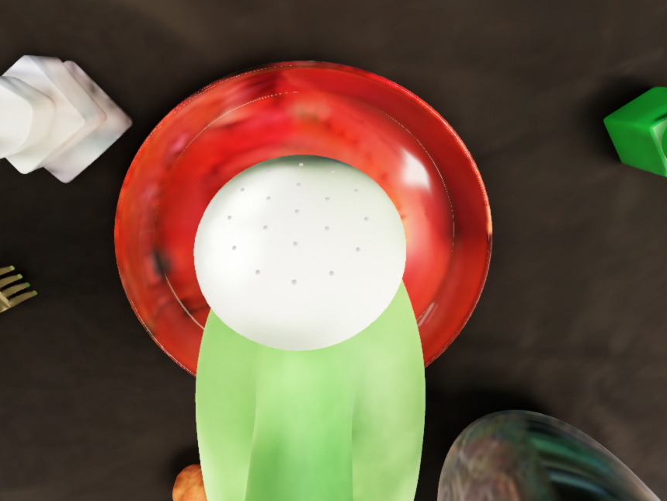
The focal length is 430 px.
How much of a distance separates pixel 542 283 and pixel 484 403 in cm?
9.5

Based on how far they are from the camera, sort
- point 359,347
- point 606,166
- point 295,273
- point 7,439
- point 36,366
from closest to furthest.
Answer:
point 295,273 < point 359,347 < point 606,166 < point 36,366 < point 7,439

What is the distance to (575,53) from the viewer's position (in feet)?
0.70

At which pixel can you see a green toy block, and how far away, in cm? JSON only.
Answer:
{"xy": [666, 147], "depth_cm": 19.8}

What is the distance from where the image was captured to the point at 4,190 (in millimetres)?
226

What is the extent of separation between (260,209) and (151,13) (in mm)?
185

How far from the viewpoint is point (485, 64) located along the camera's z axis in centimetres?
21.4

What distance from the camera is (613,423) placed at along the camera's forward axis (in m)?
0.32

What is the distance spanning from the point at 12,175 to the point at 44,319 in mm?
90

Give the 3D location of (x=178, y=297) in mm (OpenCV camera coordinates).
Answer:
(-93, 27, 254)

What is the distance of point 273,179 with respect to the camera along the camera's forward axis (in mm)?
71

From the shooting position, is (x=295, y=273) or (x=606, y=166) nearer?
(x=295, y=273)

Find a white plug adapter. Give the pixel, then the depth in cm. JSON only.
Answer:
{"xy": [6, 111], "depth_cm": 17.0}

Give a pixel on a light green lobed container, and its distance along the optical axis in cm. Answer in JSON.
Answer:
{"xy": [276, 317], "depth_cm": 6.4}

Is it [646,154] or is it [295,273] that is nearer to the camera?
[295,273]

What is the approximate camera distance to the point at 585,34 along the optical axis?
211 millimetres

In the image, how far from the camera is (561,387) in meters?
0.30

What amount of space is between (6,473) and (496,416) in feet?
1.11

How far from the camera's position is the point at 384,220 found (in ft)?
0.23

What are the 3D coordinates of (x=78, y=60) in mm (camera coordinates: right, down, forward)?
(-128, -95, 202)
